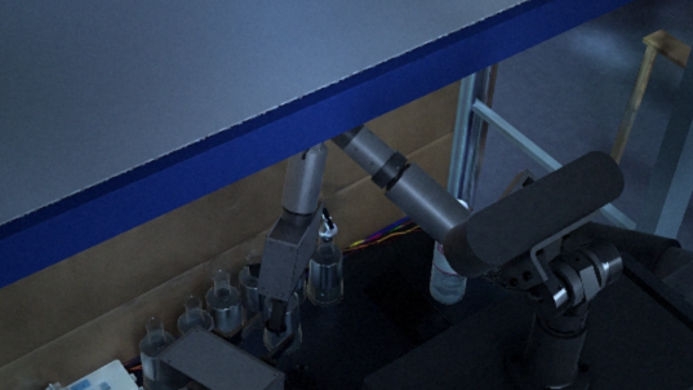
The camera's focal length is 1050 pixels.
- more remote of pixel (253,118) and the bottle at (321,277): bottle at (321,277)
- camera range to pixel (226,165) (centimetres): 92.1
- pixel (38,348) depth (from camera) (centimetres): 157.0
